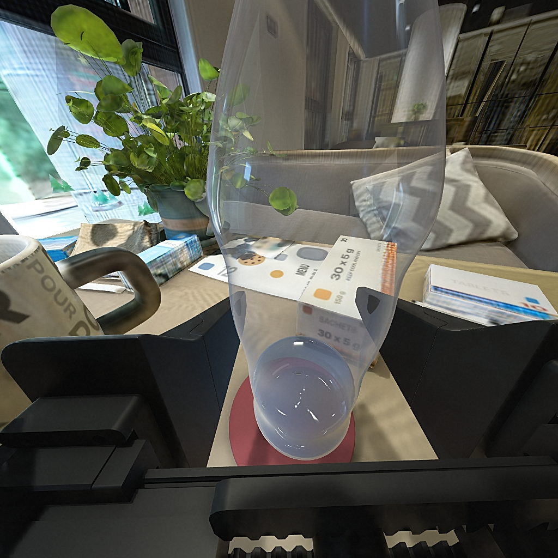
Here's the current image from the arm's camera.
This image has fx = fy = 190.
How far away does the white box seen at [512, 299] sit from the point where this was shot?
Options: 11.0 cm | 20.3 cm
20.3 cm
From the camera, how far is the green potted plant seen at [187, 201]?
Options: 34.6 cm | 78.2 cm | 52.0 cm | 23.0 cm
34.6 cm
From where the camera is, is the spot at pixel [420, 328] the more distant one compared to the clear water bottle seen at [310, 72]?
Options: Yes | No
Yes
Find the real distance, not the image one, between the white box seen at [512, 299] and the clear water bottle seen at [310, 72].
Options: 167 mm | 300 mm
300 mm
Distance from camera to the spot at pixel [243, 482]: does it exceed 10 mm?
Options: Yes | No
Yes
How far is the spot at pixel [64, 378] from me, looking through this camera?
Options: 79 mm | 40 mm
40 mm
